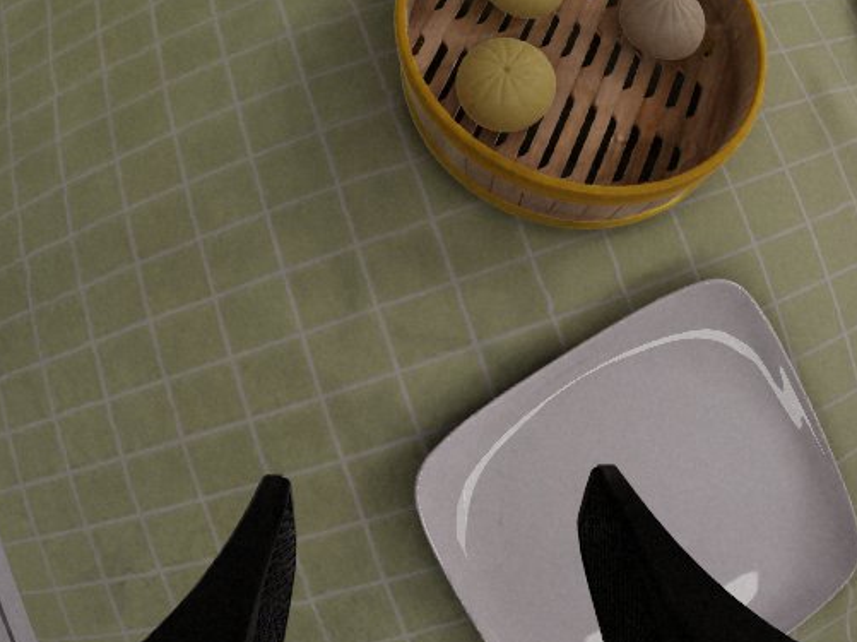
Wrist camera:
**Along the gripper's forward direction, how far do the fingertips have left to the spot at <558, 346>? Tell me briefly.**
18.6 centimetres ahead.

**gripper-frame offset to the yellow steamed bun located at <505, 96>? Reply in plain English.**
4.7 centimetres to the right, 4.1 centimetres up and 22.2 centimetres forward, relative to the hand.

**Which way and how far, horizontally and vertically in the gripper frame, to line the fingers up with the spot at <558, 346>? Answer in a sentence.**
In the gripper frame, pointing the fingers straight at the spot at <558, 346> calls for a shift of 8.3 centimetres to the right and 9.2 centimetres down.

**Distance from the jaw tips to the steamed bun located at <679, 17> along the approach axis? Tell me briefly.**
Something like 24.4 centimetres.

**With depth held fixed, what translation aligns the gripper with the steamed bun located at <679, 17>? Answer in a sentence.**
Shift 15.1 centimetres to the right and 9.1 centimetres up.

